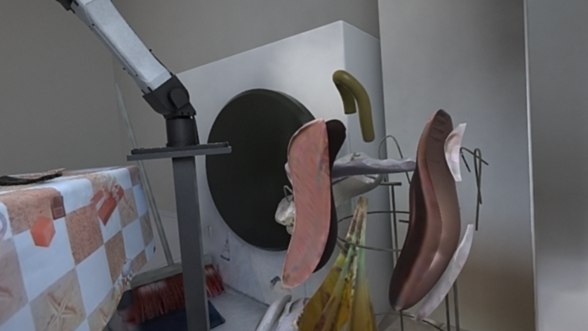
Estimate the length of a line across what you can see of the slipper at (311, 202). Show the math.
Physical size ≈ 20.2 cm
Edges: (305, 279), (318, 118)
Size in the image = √((318 − 305)² + (279 − 118)²) = 162 px
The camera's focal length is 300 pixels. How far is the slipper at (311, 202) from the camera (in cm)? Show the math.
Distance from the camera = focal length × physical size / size in the image = 300 × 20.2 / 162 = 37.4 cm
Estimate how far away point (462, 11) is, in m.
0.785
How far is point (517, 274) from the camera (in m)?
0.760
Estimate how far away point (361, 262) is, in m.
0.521
